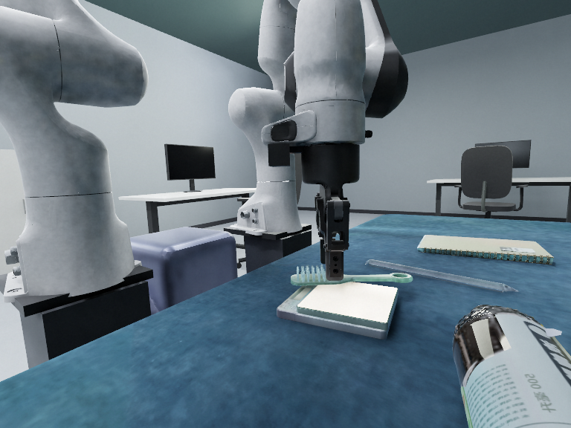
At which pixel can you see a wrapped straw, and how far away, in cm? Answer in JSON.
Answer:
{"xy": [409, 270], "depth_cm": 47.4}

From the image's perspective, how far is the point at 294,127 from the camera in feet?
1.144

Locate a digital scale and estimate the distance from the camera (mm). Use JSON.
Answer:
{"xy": [313, 307], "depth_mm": 332}

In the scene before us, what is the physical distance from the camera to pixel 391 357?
0.268 m

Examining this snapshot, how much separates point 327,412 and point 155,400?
0.425ft

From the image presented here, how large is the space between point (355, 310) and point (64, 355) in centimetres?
29.5

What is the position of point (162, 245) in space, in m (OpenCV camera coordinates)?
(-0.255, 0.066, 0.616)

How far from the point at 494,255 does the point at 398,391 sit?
0.436 meters

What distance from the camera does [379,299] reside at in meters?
0.347

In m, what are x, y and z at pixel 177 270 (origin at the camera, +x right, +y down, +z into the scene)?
(-0.220, 0.115, 0.602)

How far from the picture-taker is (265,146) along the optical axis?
78.2 cm

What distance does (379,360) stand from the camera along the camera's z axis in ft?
0.866

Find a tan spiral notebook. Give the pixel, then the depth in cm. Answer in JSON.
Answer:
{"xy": [523, 253], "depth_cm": 52.6}

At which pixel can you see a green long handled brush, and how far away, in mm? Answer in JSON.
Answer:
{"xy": [308, 281], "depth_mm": 397}

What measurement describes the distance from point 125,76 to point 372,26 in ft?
1.264

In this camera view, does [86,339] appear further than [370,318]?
Yes

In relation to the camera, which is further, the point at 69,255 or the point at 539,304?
the point at 69,255

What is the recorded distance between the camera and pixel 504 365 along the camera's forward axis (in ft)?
0.522

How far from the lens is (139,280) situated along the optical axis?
490 mm

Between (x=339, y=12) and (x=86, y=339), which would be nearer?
(x=339, y=12)

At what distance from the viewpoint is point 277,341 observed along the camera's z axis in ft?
0.979
